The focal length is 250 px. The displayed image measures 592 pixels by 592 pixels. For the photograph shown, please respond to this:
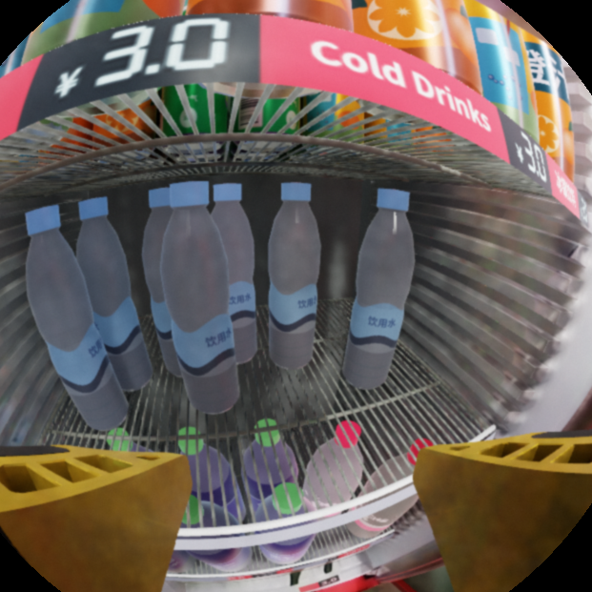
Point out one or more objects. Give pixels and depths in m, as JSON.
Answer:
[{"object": "water bottle", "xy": [51, 305], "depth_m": 0.124}, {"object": "wire shelf", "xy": [201, 437], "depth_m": 0.205}]

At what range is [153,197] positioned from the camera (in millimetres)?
201

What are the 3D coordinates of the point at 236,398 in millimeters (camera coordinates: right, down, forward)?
(-59, 104, 239)

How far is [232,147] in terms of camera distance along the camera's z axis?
21.8 centimetres

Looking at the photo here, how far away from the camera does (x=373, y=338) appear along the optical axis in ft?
0.791

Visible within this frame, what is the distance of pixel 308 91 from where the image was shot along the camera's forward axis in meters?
0.072

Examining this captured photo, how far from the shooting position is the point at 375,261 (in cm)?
21.6

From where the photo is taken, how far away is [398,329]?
24.3cm

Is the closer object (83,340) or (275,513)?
(83,340)

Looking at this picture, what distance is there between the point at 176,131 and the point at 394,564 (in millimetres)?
862

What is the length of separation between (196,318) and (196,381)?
2.53 inches

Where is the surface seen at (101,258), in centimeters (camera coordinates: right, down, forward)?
(-17.5, -3.4, 18.1)

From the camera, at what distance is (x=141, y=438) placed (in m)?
0.188

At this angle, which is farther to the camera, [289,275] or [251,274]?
[251,274]

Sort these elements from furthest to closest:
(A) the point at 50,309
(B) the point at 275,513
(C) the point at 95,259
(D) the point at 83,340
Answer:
(B) the point at 275,513
(C) the point at 95,259
(D) the point at 83,340
(A) the point at 50,309

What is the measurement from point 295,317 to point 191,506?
9.10 inches

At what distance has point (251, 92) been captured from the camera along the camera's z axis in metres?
0.075

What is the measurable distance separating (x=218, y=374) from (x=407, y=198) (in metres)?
0.229
